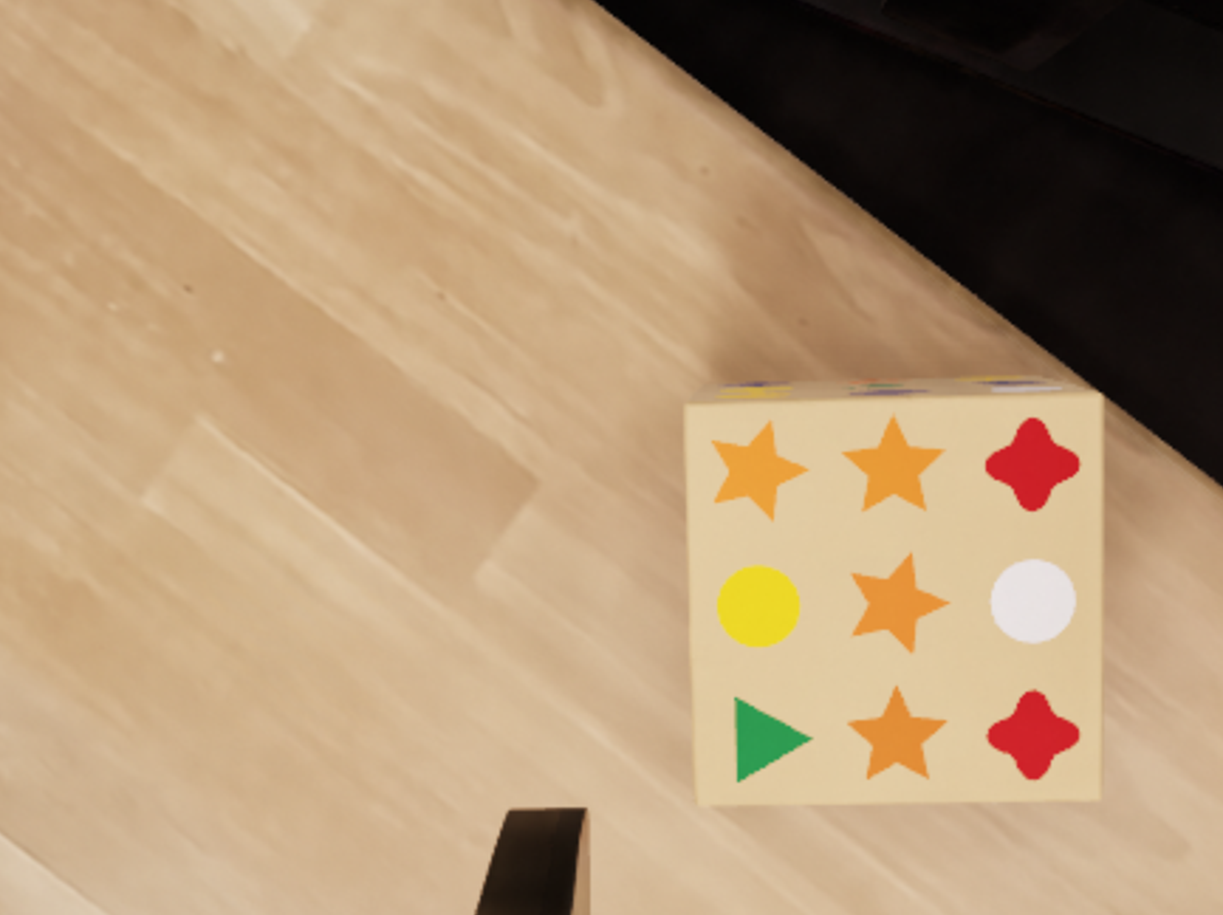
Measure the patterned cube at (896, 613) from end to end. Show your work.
Actual span ~ 5.9 cm
Edges: (893, 379), (899, 804)
Span in pixels = sqrt((899 - 893)**2 + (804 - 379)**2) = 425 px
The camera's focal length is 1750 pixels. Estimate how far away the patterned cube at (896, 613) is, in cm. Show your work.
Distance = focal length * actual span / span in pixels = 1750 * 5.9 / 425 = 24.3 cm
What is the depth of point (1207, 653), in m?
0.293
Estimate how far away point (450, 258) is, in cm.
29.1
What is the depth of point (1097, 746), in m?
0.239
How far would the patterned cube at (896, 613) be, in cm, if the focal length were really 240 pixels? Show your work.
Distance = focal length * actual span / span in pixels = 240 * 5.9 / 425 = 3.3 cm
